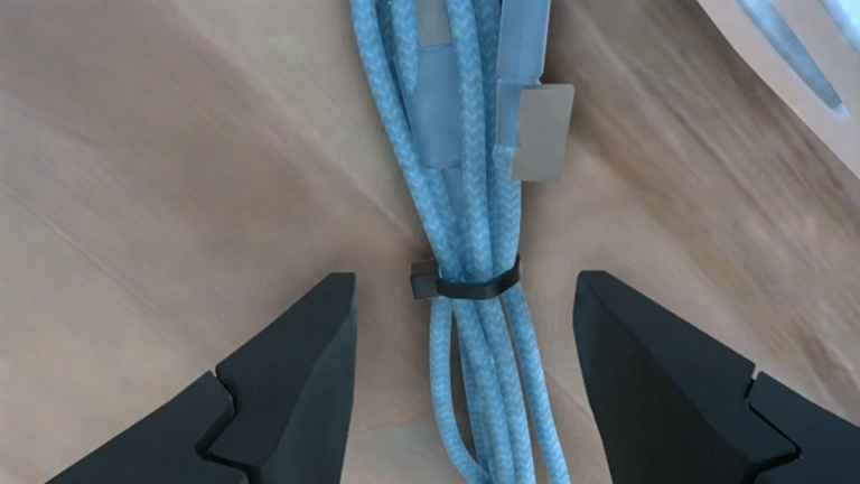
<question>How far away along the pointing direction is the spot at (364, 297) from the gripper fingertips in centimeters?</question>
<answer>approximately 1.0 cm</answer>
<question>tcp to the spot at (61, 364) along the approach axis, how far
I need it in centimeters.</question>
<answer>approximately 0.7 cm</answer>
<question>Gripper aimed at the spot at (61, 364), within 4 cm?</question>
<answer>no</answer>
<question>How far across, left or right, is the spot at (847, 344) from the jaws in centimeters?</question>
<answer>right by 6.8 cm</answer>
<question>For this frame, decide whether the end effector is aligned with the spot at (364, 297) to within 5 cm.</question>
<answer>yes</answer>
